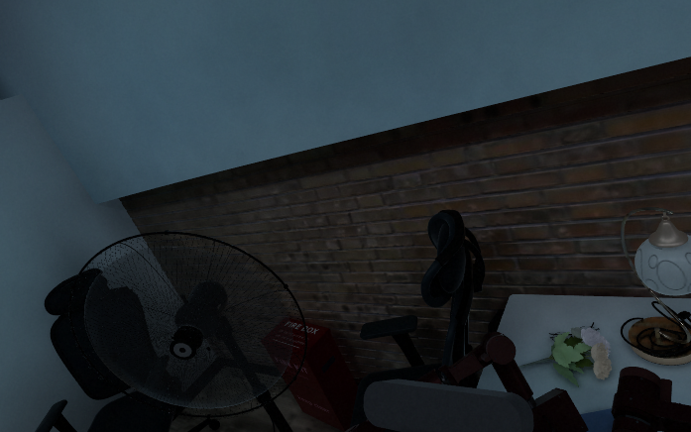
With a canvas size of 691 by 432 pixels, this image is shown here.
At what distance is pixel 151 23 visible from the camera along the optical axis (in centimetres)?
154.0

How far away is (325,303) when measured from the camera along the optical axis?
2092 mm

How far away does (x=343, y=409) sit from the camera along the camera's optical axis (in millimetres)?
2127

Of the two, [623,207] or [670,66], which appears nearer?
[670,66]

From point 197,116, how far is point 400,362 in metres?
1.416

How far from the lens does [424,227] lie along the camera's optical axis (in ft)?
5.094

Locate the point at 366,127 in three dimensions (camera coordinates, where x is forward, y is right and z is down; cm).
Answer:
(130.2, 6.4, -27.1)

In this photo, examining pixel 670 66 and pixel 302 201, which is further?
pixel 302 201

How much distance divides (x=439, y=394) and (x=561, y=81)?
0.851 m

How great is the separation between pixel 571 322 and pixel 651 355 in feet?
0.761

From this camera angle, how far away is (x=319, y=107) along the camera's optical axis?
135.3cm

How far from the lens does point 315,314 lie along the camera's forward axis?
218.2cm

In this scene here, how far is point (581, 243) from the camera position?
4.199 feet

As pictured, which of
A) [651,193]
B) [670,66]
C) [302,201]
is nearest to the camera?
[670,66]

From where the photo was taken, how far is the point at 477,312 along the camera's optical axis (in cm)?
162.4

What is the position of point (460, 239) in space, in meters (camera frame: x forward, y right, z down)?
(1.103, 0.299, 0.060)

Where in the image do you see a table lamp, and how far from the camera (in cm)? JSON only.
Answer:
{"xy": [669, 340], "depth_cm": 104.5}

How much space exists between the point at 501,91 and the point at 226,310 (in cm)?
99.2
